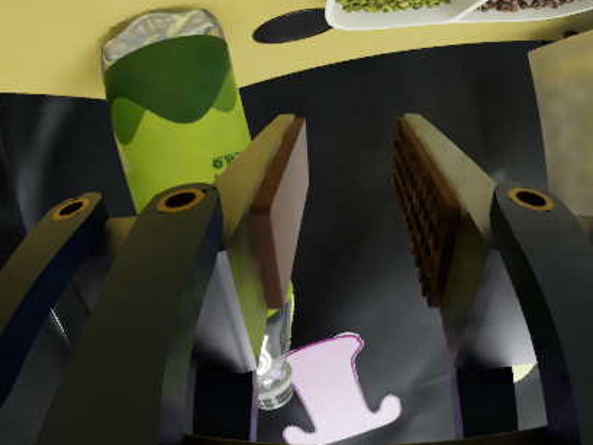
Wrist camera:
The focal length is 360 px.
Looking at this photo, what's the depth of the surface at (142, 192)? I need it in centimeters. 14.2 cm.
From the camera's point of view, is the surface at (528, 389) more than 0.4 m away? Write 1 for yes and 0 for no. 1
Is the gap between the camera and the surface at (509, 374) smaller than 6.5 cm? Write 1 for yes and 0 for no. 1
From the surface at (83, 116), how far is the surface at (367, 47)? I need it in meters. 0.411 m.
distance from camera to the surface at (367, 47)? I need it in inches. 11.8 in.
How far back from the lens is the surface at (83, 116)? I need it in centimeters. 45.4 cm.
